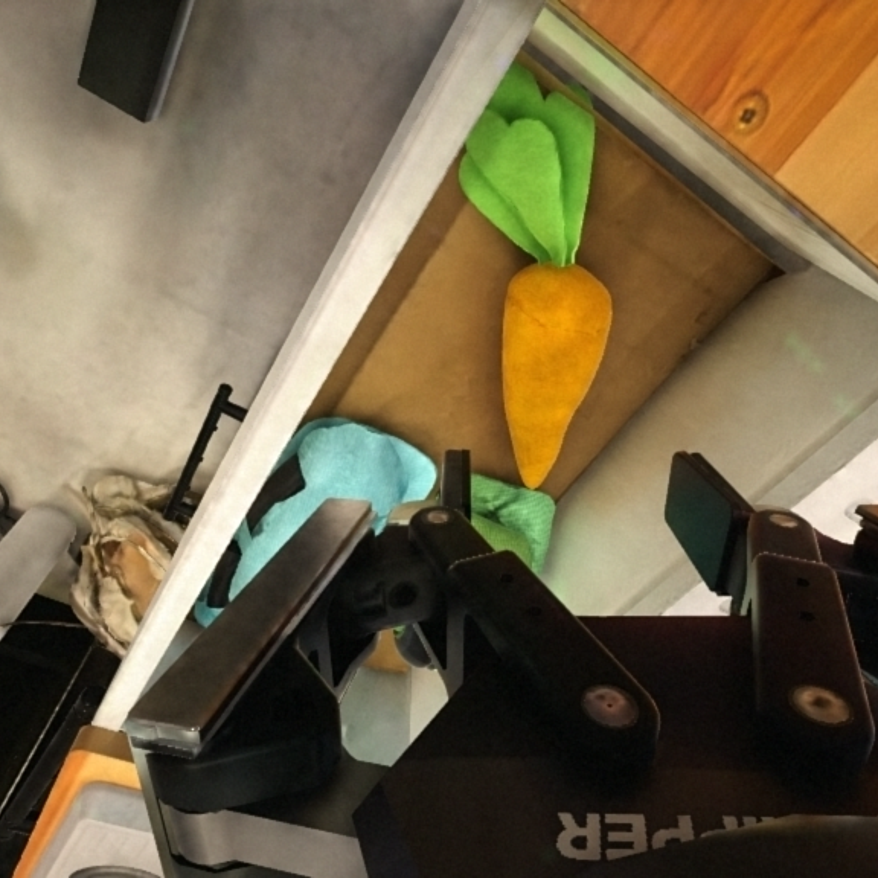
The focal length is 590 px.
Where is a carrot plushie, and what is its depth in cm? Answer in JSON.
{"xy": [512, 150], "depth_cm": 19.6}
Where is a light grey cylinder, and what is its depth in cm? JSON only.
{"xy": [9, 572], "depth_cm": 80.4}
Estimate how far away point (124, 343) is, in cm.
76.6
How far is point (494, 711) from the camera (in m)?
0.078
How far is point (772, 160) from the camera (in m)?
0.135
